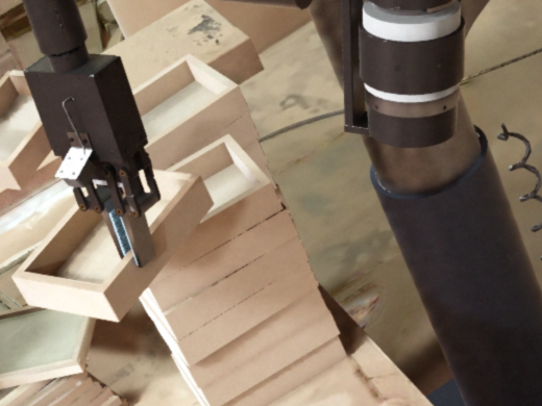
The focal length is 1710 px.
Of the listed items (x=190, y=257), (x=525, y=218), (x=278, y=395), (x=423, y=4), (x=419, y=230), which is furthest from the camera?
(x=525, y=218)

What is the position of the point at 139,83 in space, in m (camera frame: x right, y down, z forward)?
(-0.214, -0.194, 2.773)

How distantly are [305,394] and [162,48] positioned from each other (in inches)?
38.27

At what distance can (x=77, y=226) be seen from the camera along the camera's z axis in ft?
5.846

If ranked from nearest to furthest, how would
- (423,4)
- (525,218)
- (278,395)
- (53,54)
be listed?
(423,4)
(53,54)
(278,395)
(525,218)

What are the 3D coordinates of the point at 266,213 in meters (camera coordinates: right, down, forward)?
(-0.005, 0.012, 1.895)

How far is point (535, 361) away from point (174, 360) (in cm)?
52.1

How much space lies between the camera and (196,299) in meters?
1.906

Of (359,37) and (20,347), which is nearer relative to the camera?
(359,37)

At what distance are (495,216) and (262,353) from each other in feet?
1.281

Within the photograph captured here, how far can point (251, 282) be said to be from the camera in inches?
75.89

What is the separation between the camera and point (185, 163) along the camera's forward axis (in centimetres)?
196.8

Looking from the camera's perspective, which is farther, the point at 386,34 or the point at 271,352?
the point at 271,352

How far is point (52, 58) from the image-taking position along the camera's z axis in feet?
5.165

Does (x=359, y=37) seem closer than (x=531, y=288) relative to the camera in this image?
Yes

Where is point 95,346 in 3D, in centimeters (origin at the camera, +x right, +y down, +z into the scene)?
(-23.0, 18.8, 223.7)

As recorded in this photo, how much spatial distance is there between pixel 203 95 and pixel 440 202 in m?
0.324

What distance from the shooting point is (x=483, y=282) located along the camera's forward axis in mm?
2216

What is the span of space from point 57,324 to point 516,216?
1483 millimetres

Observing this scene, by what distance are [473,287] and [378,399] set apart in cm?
30.8

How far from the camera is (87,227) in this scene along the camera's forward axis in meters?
1.793

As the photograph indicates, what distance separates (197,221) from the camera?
1.750 m

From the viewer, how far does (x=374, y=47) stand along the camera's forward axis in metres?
1.365
